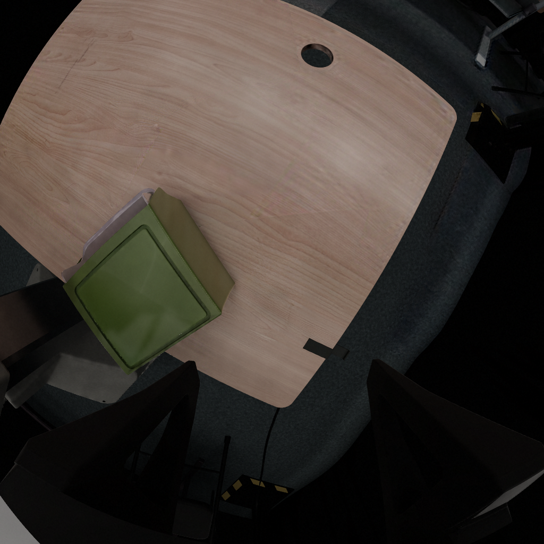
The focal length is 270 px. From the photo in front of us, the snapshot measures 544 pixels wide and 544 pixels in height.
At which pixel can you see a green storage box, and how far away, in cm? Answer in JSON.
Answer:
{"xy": [162, 251], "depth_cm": 22.9}

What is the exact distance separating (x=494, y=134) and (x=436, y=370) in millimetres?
1212

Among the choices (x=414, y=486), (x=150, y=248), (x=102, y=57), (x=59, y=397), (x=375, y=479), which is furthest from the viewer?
(x=59, y=397)

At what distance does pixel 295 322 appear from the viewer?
1.233ft

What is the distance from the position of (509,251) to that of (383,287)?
653mm

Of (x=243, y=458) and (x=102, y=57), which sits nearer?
(x=102, y=57)

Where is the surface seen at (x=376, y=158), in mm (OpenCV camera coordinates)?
(150, -164, 338)

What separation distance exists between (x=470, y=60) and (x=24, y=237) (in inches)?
76.46

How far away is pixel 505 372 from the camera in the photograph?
65.5cm

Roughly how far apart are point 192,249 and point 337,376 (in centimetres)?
101.2

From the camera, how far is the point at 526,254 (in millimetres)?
756

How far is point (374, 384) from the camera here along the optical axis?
3.71 inches

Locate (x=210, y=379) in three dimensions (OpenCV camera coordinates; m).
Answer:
(-0.266, 0.462, 1.059)

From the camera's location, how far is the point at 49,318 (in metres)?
0.362

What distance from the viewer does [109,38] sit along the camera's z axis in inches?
10.89

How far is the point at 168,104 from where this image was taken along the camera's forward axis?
1.026 ft

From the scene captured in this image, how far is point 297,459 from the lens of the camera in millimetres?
1170

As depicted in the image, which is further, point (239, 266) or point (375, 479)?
point (375, 479)
